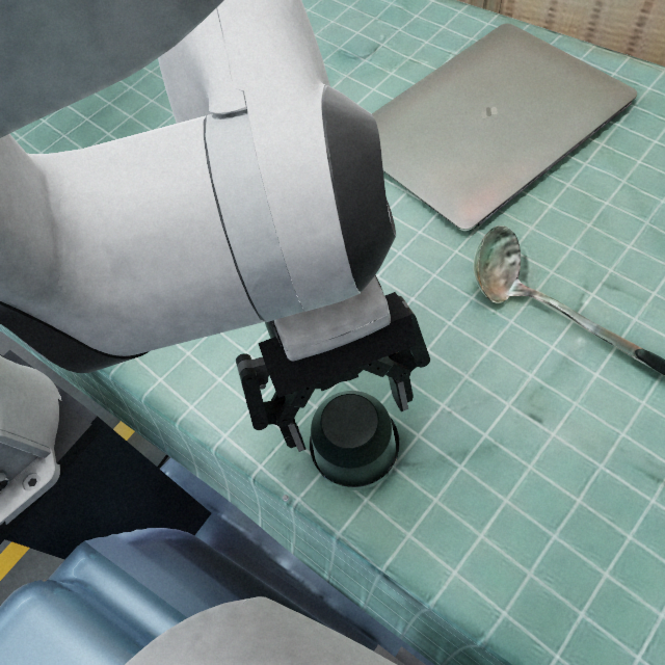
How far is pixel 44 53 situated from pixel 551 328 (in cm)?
59.9

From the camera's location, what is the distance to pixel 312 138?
0.781 ft

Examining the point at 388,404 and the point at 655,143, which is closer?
the point at 388,404

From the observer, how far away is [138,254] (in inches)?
9.41

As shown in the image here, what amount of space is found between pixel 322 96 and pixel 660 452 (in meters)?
0.459

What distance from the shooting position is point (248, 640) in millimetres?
159

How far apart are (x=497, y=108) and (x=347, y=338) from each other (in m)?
0.530

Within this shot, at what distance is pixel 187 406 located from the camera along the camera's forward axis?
2.003 ft

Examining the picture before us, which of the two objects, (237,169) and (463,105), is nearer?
(237,169)

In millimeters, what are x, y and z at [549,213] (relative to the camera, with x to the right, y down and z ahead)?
(242, -133, 684)

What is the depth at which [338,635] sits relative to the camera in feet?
0.593

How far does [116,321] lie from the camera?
0.827 ft

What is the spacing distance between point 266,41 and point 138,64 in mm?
206

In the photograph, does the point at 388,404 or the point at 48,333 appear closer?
the point at 48,333

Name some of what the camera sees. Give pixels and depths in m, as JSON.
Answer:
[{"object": "silver ladle", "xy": [496, 244], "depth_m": 0.634}, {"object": "silver laptop", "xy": [488, 101], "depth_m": 0.758}]

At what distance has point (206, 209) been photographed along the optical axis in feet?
0.776

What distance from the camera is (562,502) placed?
533 millimetres

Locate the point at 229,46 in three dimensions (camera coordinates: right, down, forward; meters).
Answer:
(-0.045, -0.125, 0.266)
